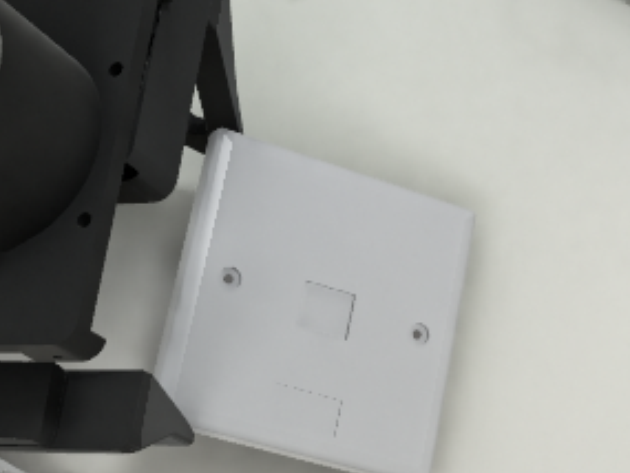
Q: So how far away from us is the white faceplate at pixel column 341, row 330 in this picture? Tell me briefly.
A: I'd estimate 19.7 in.
Q: Does the camera see the spot at column 74, row 279 from a shorter distance than the spot at column 284, row 376? Write 1 for yes and 0 for no.
A: 1
Q: I need the actual distance from the white faceplate at pixel column 341, row 330 to the spot at column 74, row 279, not the on-screen one. Tell me briefly.
A: About 4.9 in.
